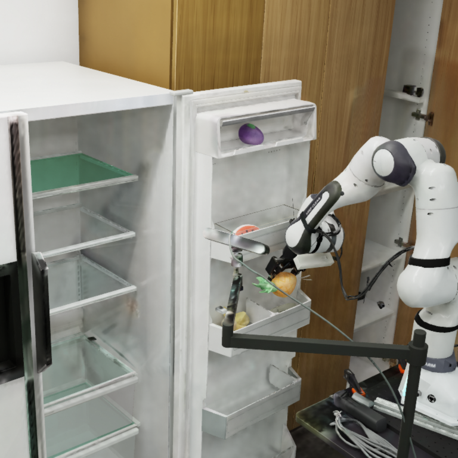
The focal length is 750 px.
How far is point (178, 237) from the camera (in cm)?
240.0
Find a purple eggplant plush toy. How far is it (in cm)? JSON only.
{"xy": [247, 130], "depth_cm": 235.4}
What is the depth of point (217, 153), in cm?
223.9
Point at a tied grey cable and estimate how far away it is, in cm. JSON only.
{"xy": [380, 444], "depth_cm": 188.8}
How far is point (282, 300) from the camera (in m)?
2.807
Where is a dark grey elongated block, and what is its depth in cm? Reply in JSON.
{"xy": [342, 401], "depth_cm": 203.7}
